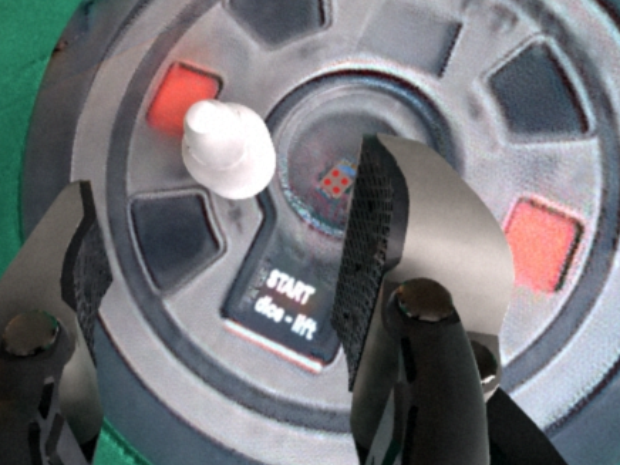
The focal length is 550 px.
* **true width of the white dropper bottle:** 0.027m.
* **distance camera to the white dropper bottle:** 0.135m.
